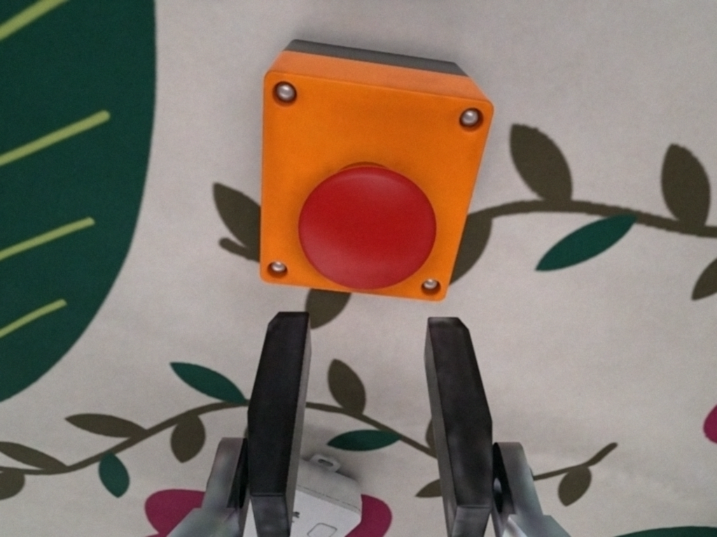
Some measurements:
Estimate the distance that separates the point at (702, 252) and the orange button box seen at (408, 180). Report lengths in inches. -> 8
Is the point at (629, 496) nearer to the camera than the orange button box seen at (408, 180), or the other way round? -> orange button box seen at (408, 180)
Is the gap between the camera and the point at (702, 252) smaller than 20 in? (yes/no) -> yes
